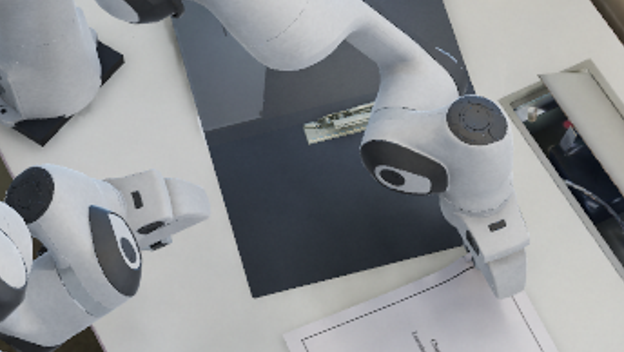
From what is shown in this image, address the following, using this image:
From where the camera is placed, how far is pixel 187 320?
122.66 inches

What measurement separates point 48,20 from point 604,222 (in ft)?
2.540

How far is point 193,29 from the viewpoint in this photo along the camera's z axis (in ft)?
10.992

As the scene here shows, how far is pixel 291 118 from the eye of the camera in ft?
10.762

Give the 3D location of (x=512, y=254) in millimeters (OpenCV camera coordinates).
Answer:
(239, 94, 2977)

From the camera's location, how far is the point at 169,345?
3.096 m

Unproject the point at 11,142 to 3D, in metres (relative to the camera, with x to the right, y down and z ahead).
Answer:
(-0.398, -0.045, 3.289)

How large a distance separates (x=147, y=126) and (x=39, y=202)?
0.564m

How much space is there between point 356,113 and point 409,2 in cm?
19.2

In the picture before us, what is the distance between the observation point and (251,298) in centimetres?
312.8

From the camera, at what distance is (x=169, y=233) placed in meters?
2.938

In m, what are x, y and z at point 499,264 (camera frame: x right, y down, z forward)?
(0.224, 0.105, 2.974)

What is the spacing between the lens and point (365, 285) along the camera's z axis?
3129mm

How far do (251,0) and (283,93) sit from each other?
0.569 m

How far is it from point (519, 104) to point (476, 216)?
0.366m

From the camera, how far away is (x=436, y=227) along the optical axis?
317.0cm

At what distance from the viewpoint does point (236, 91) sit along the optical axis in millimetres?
3303
